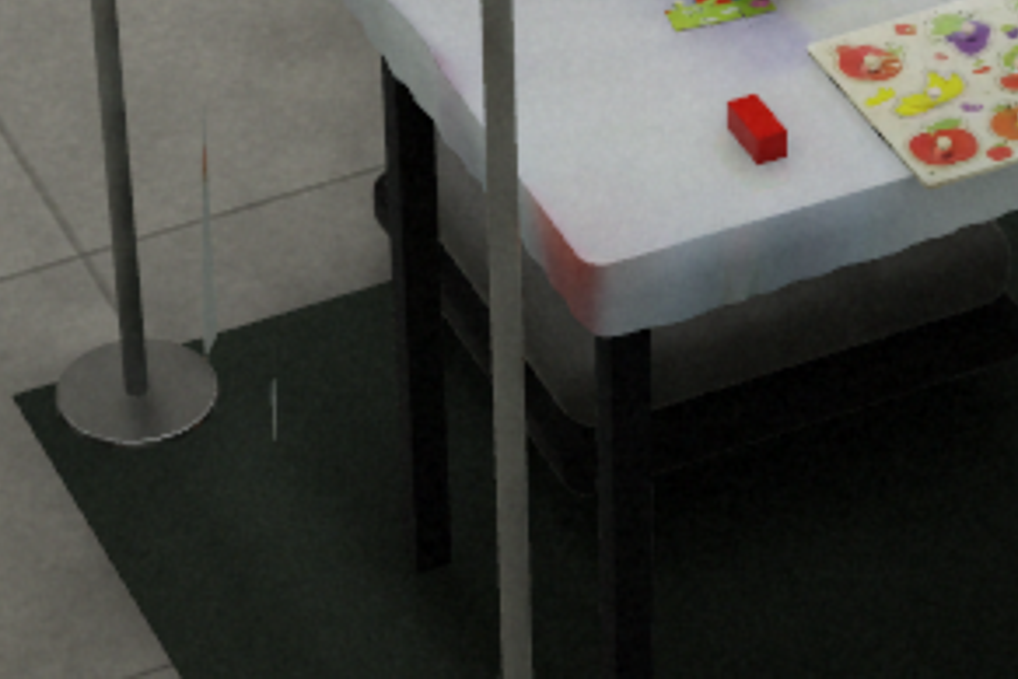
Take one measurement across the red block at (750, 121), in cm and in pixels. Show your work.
True size: about 6.5 cm
Endpoints: (731, 98), (780, 157)
Size in the image = sqrt((780 - 731)^2 + (157 - 98)^2) = 77 px
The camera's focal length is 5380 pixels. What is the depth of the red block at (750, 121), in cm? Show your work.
Distance from the camera = focal length * true size / size in the image = 5380 * 6.5 / 77 = 454.2 cm
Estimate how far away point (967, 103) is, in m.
4.370
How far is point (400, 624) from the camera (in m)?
4.980
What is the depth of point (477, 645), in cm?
495.6
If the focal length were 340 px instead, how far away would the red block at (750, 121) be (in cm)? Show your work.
Distance from the camera = focal length * true size / size in the image = 340 * 6.5 / 77 = 28.7 cm
